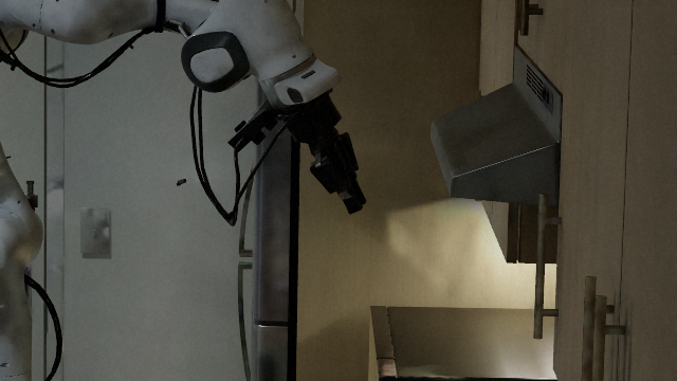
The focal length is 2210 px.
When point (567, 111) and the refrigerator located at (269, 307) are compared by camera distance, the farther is the refrigerator located at (269, 307).
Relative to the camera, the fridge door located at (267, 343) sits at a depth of 16 feet.
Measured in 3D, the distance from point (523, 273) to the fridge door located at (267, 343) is 2 feet.
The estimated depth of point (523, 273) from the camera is 15 feet.
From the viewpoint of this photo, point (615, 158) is 8 feet away.
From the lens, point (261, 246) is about 15 feet away.
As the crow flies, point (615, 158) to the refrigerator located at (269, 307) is 8 feet.
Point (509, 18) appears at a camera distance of 13 feet.
